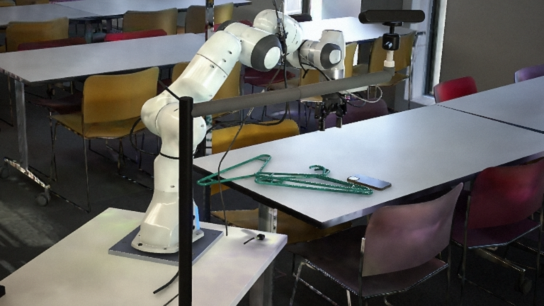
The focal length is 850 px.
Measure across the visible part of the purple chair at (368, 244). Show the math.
Actual size ≈ 58.5 cm
Edges: (296, 244), (451, 244)
Size in the image = 451 - 296 = 155 px
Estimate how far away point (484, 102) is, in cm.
423.2
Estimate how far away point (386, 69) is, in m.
2.119
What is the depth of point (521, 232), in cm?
349.5
